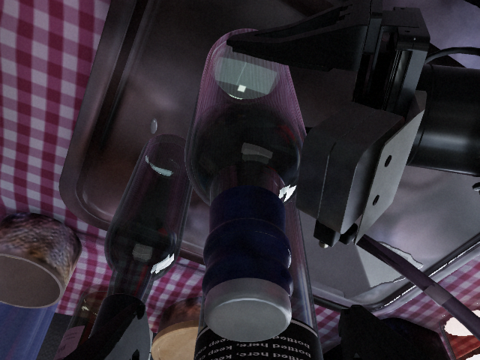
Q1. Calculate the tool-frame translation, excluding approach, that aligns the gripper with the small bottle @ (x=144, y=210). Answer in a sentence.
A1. Move the gripper 6.2 centimetres to the left and 2.8 centimetres down.

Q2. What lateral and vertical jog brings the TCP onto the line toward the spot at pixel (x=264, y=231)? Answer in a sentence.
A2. For the TCP to aim directly at the spot at pixel (x=264, y=231), the required in-plane correction is 0.6 centimetres to the right and 2.0 centimetres up.

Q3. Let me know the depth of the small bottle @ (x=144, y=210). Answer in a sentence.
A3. The distance from the camera to the small bottle @ (x=144, y=210) comes out to 22.3 centimetres.

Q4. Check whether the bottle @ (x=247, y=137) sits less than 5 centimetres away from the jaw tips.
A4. no

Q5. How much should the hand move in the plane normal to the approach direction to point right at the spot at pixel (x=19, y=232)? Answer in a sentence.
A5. The gripper should go 22.1 centimetres to the left and 11.1 centimetres down.

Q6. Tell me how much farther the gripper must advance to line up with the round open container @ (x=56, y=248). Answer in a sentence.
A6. The gripper's remaining advance to be level with the round open container @ (x=56, y=248) is 22.1 centimetres.

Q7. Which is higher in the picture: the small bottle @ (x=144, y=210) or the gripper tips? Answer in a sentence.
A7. The small bottle @ (x=144, y=210) is higher in the picture.

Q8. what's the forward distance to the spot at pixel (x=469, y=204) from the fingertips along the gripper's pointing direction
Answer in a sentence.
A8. Looking down the gripper's axis, the fingertips are behind the spot at pixel (x=469, y=204) by 22.5 centimetres.

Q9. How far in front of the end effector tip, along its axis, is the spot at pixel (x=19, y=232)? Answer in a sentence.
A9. Along the tool axis, the spot at pixel (x=19, y=232) sits beyond the tool tip by 21.9 centimetres.

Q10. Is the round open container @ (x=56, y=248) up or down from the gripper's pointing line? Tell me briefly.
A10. You'd move down.

